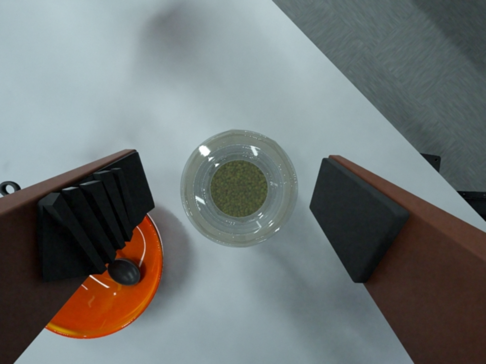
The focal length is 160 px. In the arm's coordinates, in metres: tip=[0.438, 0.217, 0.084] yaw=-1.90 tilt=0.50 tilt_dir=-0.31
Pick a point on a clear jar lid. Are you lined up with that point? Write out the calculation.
Clear jar lid: at (235, 199)
Where the gripper would land: (236, 182)
Offset right in the image ≈ -0.001 m
Offset up in the image ≈ -0.011 m
Image right, in the arm's axes = (cos(yaw), sin(yaw)) = (cos(-1.90), sin(-1.90)) = (-0.323, -0.946)
Image up, in the arm's axes = (-sin(yaw), cos(yaw)) = (0.946, -0.323)
Move = offset right × image right + offset up × image up = -0.001 × (-0.323, -0.946) + (-0.011) × (0.946, -0.323) = (-0.010, 0.004) m
Goal = tip + move = (0.438, 0.217) + (-0.010, 0.004) = (0.428, 0.221) m
Distance to move = √((-0.010)² + 0.004²) = 0.011 m
Lined up (within 0.02 m)? 0.011 < 0.02, so yes
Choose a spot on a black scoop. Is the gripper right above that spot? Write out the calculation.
Black scoop: at (122, 268)
Where the gripper would land: (236, 182)
Offset right in the image ≈ -0.185 m
Offset up in the image ≈ -0.140 m
Image right, in the arm's axes = (cos(yaw), sin(yaw)) = (cos(-1.90), sin(-1.90)) = (-0.323, -0.946)
Image up, in the arm's axes = (-sin(yaw), cos(yaw)) = (0.946, -0.323)
Move = offset right × image right + offset up × image up = -0.185 × (-0.323, -0.946) + (-0.140) × (0.946, -0.323) = (-0.073, 0.220) m
Goal = tip + move = (0.438, 0.217) + (-0.073, 0.220) = (0.365, 0.437) m
Distance to move = √((-0.073)² + 0.220²) = 0.232 m
Lined up (within 0.02 m)? 0.232 ≥ 0.02, so no
